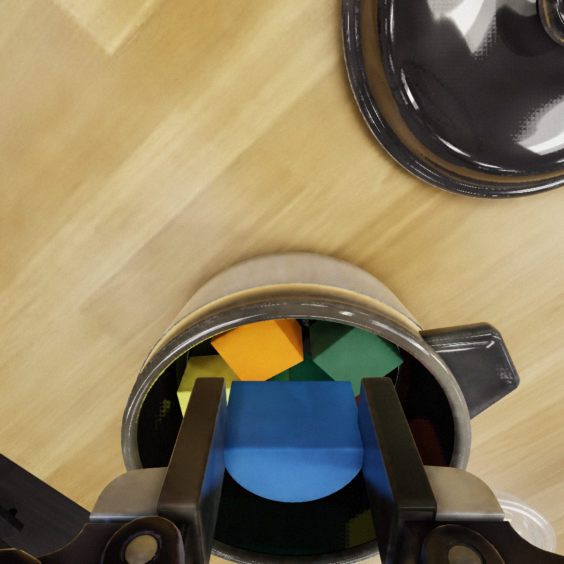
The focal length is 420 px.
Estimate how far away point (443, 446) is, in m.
0.158
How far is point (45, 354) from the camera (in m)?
0.200
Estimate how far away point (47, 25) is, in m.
0.144
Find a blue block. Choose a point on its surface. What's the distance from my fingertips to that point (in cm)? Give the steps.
Where the fingertips would meet: pixel (293, 411), depth ~ 10.9 cm
Blue block: pixel (292, 450), depth ~ 10.1 cm
Forward = object depth - fingertip depth = 10.1 - 10.9 = -0.8 cm
Right of the fingertips ~ 0.0 cm
Down from the fingertips ~ 0.7 cm
Total distance = sqrt(forward**2 + right**2 + down**2) = sqrt((-0.8)**2 + 0.0**2 + 0.7**2) = 1.1 cm
